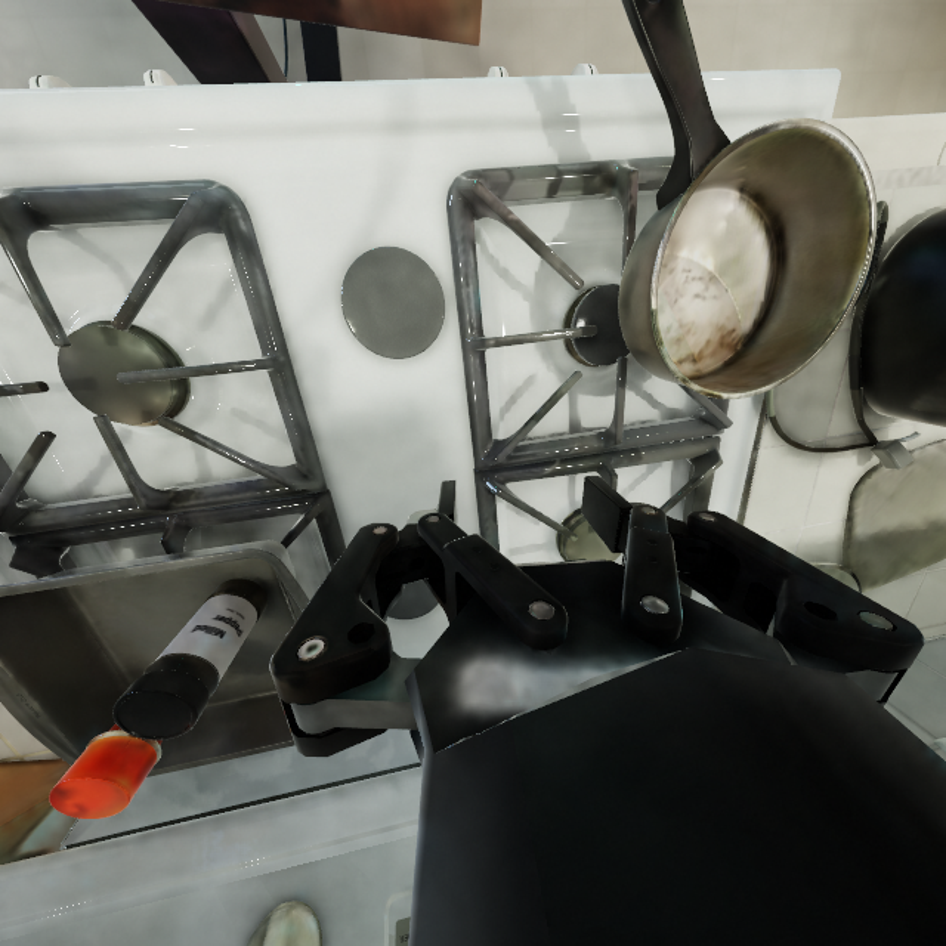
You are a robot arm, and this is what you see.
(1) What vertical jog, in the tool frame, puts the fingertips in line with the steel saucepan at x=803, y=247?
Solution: up by 5.5 inches
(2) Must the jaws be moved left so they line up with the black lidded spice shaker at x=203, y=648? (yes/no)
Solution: yes
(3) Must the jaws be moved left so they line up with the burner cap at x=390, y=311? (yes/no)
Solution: yes
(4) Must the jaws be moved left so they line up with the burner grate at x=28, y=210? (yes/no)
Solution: yes
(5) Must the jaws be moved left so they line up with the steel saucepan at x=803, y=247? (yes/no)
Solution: no
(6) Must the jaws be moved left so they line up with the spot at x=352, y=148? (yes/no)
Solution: yes
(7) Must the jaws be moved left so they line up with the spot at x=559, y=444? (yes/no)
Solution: no
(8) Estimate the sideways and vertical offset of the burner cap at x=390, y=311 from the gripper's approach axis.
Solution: left by 3.2 inches; up by 3.8 inches
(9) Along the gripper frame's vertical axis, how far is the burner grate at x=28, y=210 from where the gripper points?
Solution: up by 5.9 inches
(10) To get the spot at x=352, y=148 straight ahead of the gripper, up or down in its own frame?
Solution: up
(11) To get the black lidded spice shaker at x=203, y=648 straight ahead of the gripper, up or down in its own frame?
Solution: down
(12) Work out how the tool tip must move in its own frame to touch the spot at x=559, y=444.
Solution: right by 2.7 inches; down by 0.8 inches; forward by 5.9 inches
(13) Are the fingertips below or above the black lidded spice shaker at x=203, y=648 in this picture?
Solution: above
